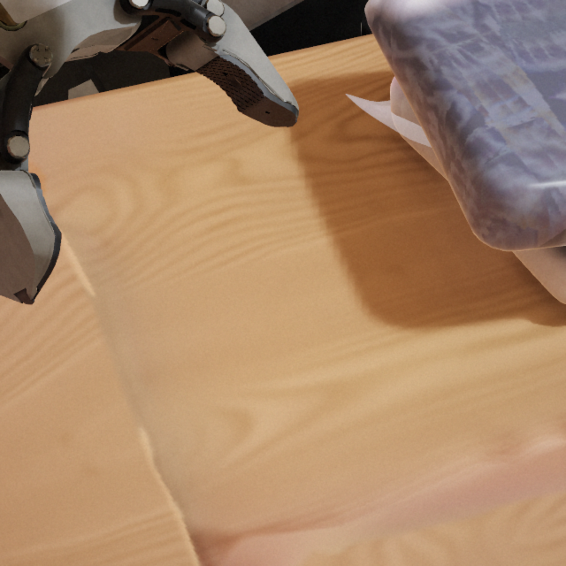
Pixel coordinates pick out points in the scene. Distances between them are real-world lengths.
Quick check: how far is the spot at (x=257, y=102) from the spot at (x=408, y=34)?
40.9 cm
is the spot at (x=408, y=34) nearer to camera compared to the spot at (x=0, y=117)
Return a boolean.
false
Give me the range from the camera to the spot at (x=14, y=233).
53.0 cm
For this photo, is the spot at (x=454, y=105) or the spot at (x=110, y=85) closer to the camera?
the spot at (x=454, y=105)
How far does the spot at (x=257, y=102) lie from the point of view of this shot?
60.5 cm
